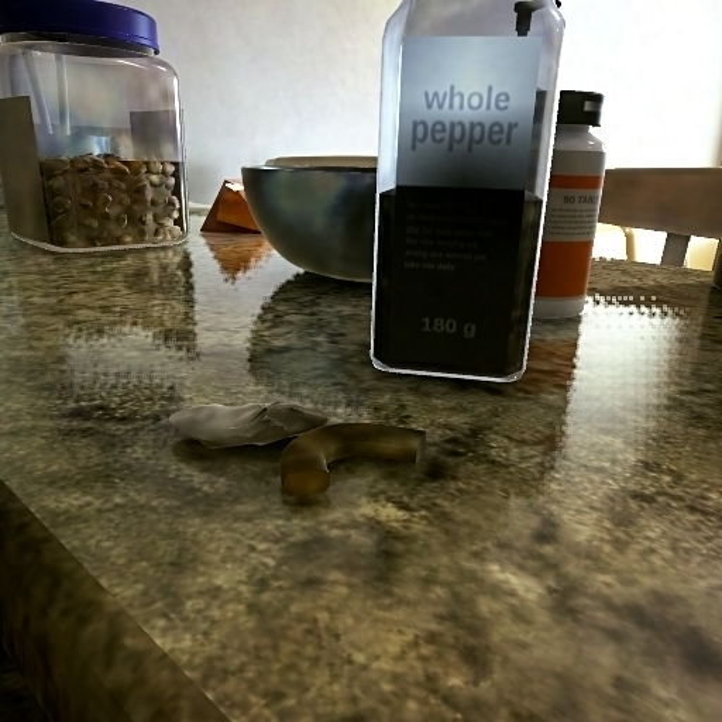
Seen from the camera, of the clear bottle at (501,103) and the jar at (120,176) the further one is the jar.
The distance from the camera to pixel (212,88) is 93.0 centimetres.
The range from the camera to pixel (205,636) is 9.8 centimetres.
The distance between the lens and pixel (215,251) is 47.6 centimetres.
